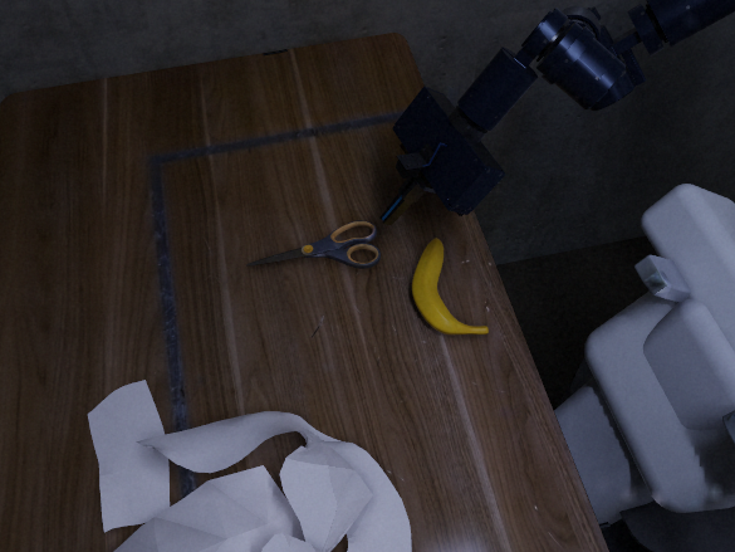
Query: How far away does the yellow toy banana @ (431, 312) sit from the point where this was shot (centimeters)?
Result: 93.7
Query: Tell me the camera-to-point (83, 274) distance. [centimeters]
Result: 101.4
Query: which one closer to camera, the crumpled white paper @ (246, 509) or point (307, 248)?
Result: crumpled white paper @ (246, 509)
